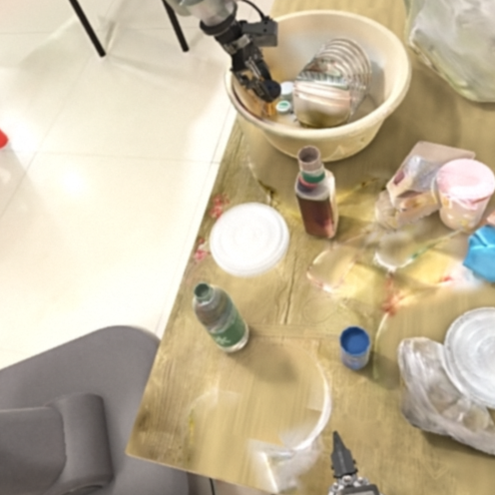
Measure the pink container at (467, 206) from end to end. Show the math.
Actual size ≈ 12.3 cm
Endpoints: (466, 158), (466, 230)
Size in the image = 230 - 158 = 72 px
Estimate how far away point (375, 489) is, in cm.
51.9
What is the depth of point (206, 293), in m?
0.742
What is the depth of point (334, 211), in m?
0.913
